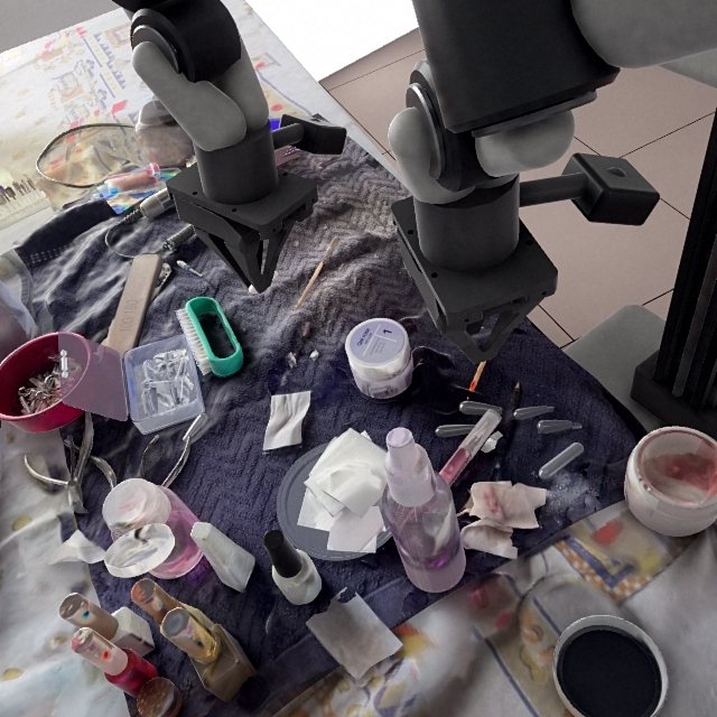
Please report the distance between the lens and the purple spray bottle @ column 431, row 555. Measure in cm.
Depth: 42.9 cm.
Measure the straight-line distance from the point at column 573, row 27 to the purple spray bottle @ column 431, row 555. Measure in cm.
Approximately 30.8 cm.
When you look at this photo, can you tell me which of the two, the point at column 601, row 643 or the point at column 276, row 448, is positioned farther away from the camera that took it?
My answer is the point at column 276, row 448.
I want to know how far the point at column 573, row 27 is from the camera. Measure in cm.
It's about 22.2 cm away.
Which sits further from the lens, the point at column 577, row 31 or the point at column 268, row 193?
The point at column 268, row 193.
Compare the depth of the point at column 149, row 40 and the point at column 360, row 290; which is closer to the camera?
Looks like the point at column 149, row 40.
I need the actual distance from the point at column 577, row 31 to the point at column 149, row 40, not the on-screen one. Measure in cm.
About 31.4 cm.
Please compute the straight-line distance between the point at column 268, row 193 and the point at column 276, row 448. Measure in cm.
My estimate is 20.2 cm.
